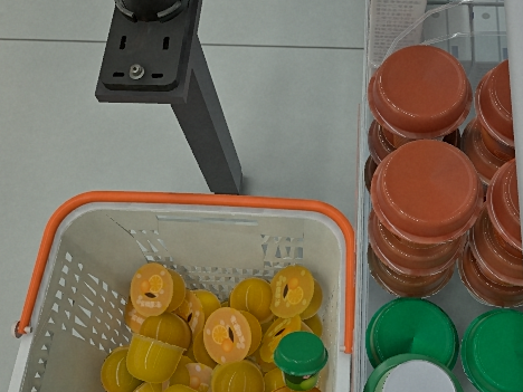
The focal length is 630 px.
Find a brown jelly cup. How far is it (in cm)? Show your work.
Pixel: (425, 74)
Edge pixels: (374, 118), (465, 72)
Apparent size = √((465 − 374)² + (118 − 72)²) = 102 px
Actual size ≈ 5.6 cm
Depth = focal length × actual size / apparent size = 630 × 5.6 / 102 = 34.6 cm
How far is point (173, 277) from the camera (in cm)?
78.2
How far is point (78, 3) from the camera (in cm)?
112.7
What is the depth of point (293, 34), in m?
1.076
